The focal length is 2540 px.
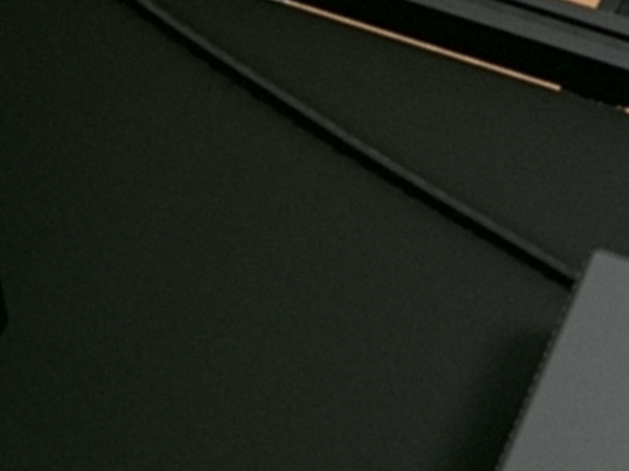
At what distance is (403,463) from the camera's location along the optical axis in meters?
1.109

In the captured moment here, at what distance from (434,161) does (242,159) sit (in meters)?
0.090

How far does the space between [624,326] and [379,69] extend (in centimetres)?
22.6

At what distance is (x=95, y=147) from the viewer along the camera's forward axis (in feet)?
3.955

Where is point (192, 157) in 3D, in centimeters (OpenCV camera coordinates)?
(-5.7, -3.7, 120.2)

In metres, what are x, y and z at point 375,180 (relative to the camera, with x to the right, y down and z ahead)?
(0.029, -0.026, 1.193)

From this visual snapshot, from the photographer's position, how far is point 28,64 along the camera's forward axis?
4.047ft

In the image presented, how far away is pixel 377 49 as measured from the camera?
123.7cm

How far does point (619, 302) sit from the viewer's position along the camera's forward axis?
3.517 ft

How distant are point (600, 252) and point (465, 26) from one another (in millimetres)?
180

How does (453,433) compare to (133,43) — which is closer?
(453,433)

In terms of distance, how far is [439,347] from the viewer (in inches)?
44.95

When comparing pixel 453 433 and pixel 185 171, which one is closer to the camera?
pixel 453 433

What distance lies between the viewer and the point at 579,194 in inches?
46.78

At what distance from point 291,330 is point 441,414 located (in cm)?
8.0

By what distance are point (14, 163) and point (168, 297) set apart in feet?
0.349

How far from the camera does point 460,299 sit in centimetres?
115.6

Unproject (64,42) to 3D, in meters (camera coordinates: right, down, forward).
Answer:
(-0.122, -0.094, 1.241)

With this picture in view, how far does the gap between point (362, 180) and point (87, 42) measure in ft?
0.515

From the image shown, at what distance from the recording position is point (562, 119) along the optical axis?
121.2 cm

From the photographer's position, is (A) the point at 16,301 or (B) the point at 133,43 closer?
(A) the point at 16,301
